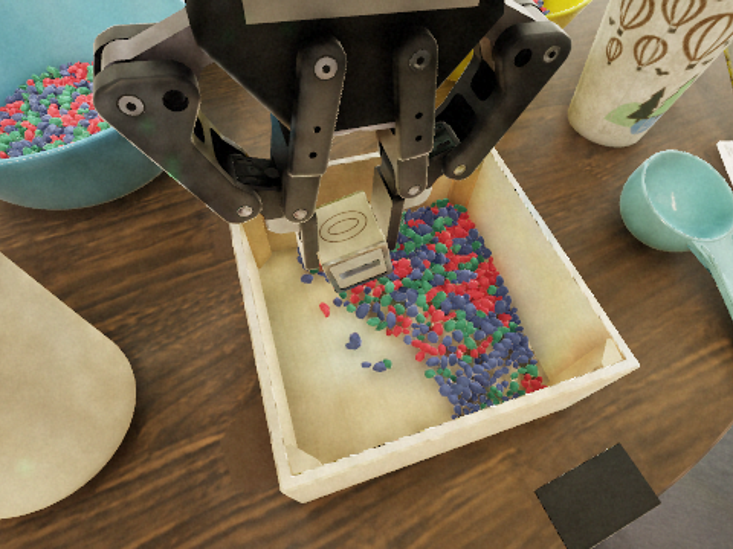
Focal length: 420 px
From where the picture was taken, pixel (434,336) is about twenty-one centimetres away.
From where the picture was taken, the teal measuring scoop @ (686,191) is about twenty-six centimetres away.
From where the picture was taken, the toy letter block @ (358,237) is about eighteen centimetres away.
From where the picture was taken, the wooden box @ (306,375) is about twenty centimetres away.
